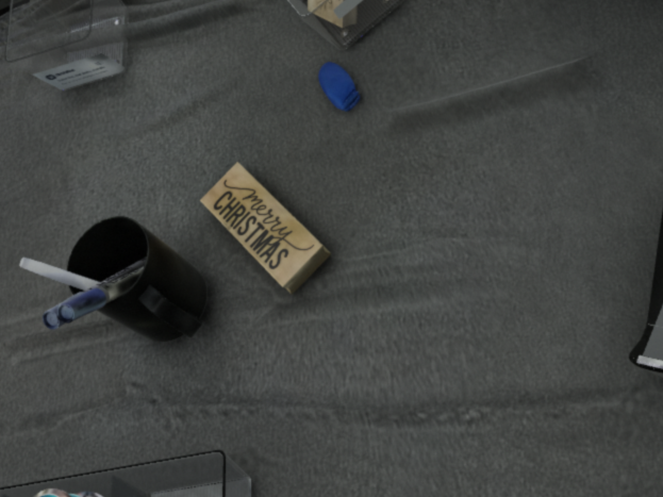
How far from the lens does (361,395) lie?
100.9 centimetres

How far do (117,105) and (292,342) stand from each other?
0.357m

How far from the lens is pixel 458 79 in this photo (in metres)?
1.094

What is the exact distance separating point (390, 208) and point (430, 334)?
13.0cm

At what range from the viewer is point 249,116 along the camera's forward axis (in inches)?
46.44

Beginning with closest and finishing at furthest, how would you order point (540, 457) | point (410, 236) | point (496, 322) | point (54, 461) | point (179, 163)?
point (540, 457) → point (496, 322) → point (410, 236) → point (54, 461) → point (179, 163)

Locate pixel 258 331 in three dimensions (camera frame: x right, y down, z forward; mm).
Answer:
(-65, 73, 1076)

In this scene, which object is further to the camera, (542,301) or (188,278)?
(188,278)

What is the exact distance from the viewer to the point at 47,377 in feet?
3.801

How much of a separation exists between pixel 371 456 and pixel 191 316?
0.198 meters

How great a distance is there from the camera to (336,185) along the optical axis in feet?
3.622

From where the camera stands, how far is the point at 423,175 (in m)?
1.068

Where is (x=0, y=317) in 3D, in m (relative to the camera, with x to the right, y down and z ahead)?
(-0.324, 0.068, 1.213)

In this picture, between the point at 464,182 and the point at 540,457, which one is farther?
the point at 464,182

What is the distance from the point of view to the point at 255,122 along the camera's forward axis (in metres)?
1.173

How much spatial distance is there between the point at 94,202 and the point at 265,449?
340 millimetres

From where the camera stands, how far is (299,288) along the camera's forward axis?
1.074 m
